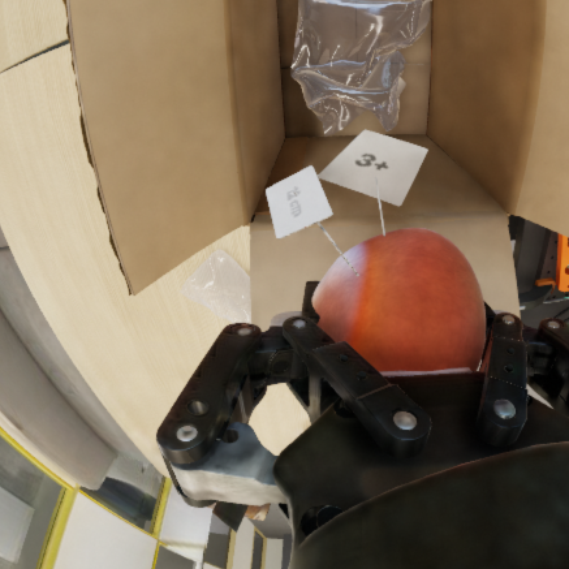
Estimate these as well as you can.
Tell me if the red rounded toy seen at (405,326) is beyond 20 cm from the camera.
no
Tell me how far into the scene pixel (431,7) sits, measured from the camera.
The depth is 32.5 cm.
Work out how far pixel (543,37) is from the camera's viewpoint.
Estimated at 14.7 cm.
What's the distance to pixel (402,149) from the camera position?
12.1 cm from the camera.
